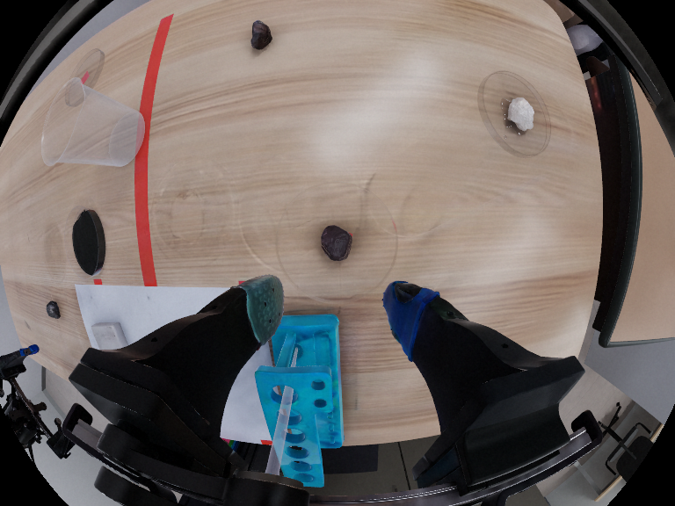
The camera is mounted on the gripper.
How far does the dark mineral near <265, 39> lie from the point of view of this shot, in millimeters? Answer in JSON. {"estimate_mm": 165}
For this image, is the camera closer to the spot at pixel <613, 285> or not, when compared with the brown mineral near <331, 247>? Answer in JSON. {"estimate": false}
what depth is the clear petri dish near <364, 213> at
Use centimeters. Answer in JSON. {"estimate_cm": 20.0}
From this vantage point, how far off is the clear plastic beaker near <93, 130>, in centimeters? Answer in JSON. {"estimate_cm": 12.0}
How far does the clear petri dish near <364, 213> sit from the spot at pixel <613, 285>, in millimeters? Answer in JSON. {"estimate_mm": 417}
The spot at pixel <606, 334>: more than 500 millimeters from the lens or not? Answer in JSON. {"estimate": false}
